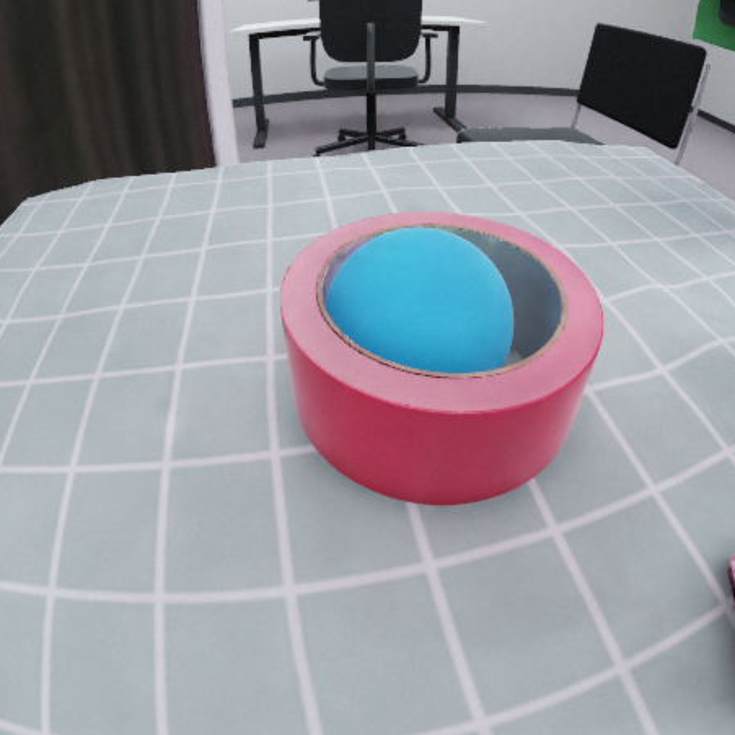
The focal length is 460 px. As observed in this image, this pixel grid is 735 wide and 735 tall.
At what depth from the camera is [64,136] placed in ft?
1.026

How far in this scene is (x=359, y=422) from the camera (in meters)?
0.117

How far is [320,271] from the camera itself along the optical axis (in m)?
0.143

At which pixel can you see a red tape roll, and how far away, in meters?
[377,434], 0.116 meters

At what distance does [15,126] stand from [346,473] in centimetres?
40.0

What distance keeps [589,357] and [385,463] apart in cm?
6.1

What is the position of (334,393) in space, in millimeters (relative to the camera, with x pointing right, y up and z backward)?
(-8, -7, -115)

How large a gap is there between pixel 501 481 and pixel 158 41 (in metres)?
0.428

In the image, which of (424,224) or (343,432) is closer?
(343,432)

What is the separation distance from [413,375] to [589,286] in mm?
71

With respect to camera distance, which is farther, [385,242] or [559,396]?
[385,242]

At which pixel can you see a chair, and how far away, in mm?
[613, 75], 974 mm

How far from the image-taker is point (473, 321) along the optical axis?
11.9cm

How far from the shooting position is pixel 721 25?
0.123 meters

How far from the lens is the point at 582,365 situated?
0.364 feet

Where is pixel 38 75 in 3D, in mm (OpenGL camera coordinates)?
(-289, 223, -265)

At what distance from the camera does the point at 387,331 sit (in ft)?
0.390

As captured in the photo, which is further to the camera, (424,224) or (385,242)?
(424,224)

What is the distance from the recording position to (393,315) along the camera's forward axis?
0.118m
